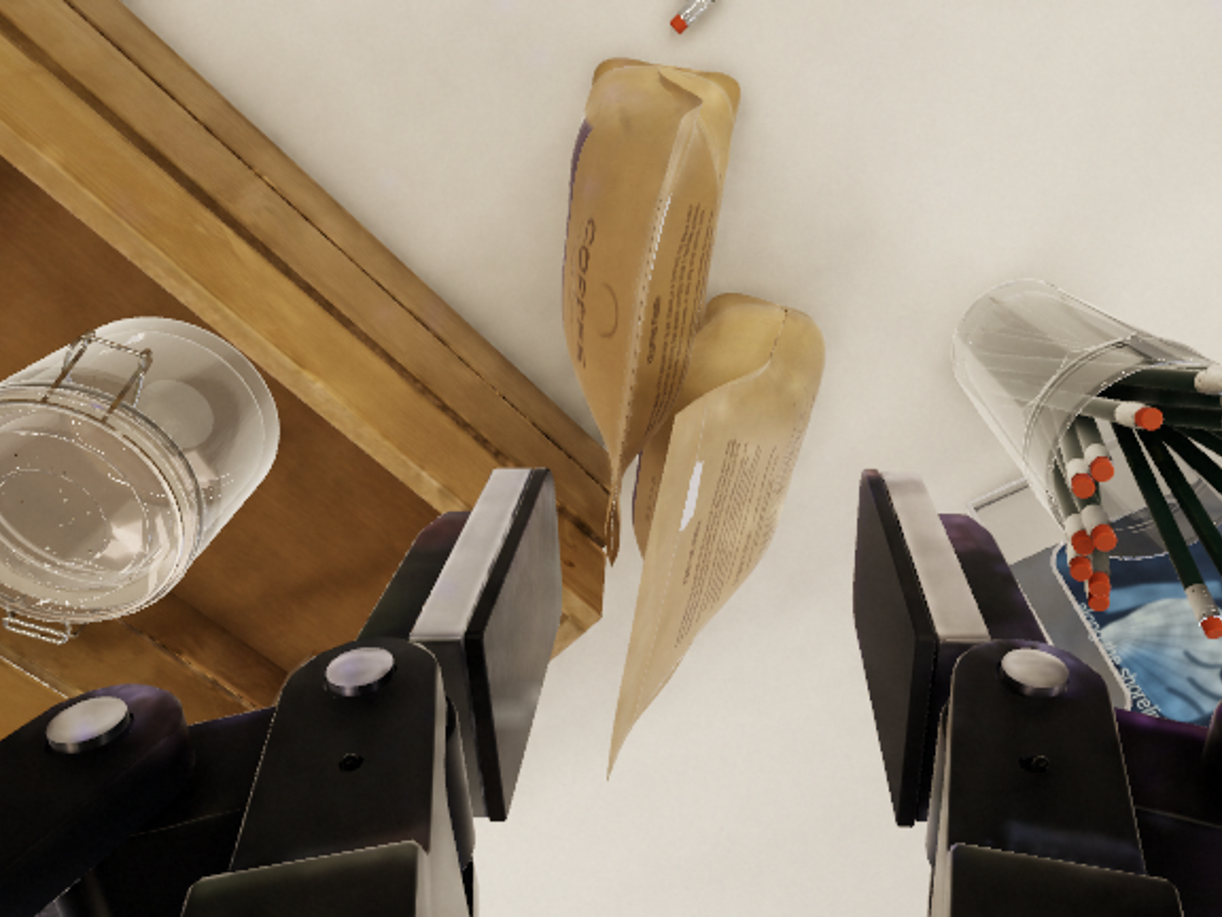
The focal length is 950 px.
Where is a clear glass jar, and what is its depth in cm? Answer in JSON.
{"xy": [141, 434], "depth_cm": 34.0}
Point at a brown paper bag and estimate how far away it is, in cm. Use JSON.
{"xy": [739, 383], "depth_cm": 31.1}
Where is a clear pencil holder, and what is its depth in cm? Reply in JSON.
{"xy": [1051, 364], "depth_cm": 35.3}
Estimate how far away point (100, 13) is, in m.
0.35
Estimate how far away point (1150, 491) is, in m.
0.36
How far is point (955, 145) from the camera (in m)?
0.42
